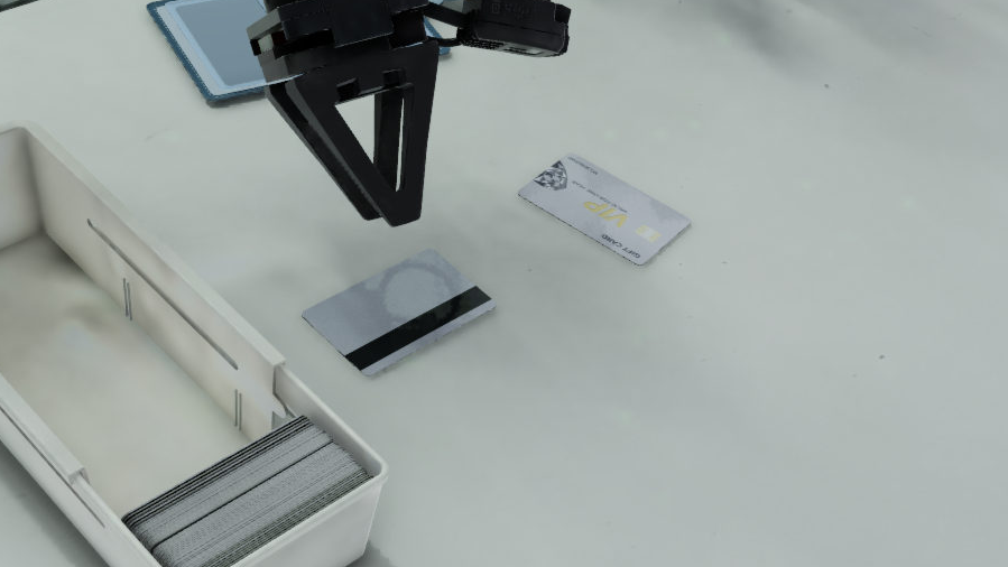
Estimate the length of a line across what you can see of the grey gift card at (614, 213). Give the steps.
Real size ≈ 8.5 cm
Edge pixels: (541, 172), (667, 243)
Size in the image = sqrt((667 - 541)^2 + (243 - 172)^2) = 145 px
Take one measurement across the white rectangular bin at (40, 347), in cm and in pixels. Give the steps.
Real size ≈ 10.8 cm
Edge pixels: (7, 448), (202, 279)
Size in the image = sqrt((202 - 7)^2 + (448 - 279)^2) = 258 px
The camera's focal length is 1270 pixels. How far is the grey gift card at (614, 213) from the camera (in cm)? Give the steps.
Distance = focal length * real size / size in the image = 1270 * 8.5 / 145 = 74.4 cm
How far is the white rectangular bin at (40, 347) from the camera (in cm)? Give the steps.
Distance = focal length * real size / size in the image = 1270 * 10.8 / 258 = 53.2 cm
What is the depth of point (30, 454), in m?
0.523
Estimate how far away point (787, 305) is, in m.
0.682
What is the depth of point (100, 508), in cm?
47.1
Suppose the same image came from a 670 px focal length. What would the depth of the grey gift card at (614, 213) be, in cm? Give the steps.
Distance = focal length * real size / size in the image = 670 * 8.5 / 145 = 39.3 cm
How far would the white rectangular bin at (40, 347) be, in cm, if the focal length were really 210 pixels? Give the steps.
Distance = focal length * real size / size in the image = 210 * 10.8 / 258 = 8.8 cm
